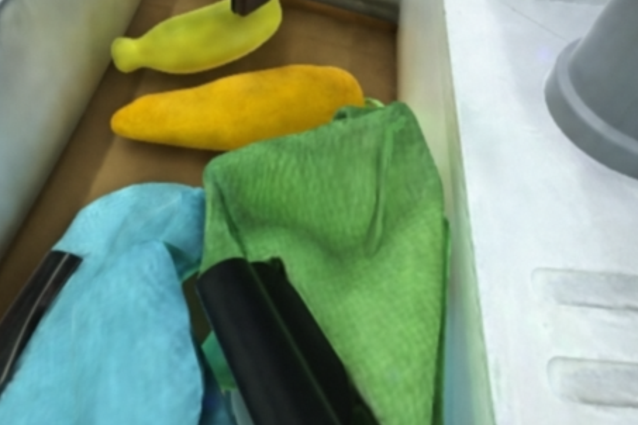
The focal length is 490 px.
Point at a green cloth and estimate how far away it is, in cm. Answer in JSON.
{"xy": [357, 332], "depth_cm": 10.6}
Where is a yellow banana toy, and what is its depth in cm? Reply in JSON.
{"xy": [226, 34], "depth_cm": 23.5}
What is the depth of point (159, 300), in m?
0.103
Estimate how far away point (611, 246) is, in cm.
10.9
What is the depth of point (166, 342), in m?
0.095
